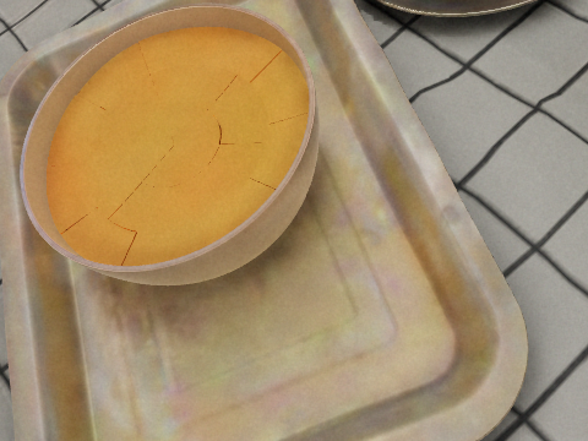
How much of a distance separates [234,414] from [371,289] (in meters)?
0.069

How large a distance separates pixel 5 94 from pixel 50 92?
86mm

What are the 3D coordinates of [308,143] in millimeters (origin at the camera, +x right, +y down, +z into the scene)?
(5, -25, 214)

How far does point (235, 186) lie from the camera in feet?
0.743

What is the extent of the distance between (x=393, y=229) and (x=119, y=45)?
13.7 centimetres

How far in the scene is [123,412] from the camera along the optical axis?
0.248m

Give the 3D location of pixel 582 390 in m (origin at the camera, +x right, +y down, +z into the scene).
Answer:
(0.095, 0.056, 0.214)

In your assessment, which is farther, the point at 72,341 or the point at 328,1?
the point at 328,1

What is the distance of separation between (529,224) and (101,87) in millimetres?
179

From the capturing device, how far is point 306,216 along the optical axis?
0.266 metres

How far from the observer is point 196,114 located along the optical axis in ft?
0.816

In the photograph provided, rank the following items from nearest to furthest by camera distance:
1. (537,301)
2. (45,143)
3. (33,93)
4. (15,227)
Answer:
(537,301) → (45,143) → (15,227) → (33,93)

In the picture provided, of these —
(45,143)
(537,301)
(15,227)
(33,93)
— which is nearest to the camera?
(537,301)

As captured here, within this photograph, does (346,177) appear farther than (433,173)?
Yes

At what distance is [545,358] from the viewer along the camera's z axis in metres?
0.221

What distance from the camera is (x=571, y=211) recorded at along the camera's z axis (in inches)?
9.53

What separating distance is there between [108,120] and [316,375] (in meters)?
0.130

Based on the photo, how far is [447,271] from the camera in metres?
0.232

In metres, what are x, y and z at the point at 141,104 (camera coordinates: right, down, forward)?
(-0.061, -0.047, 0.257)

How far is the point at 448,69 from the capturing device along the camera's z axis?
0.285m

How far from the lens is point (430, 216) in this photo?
0.786ft

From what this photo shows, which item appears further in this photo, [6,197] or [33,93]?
[33,93]
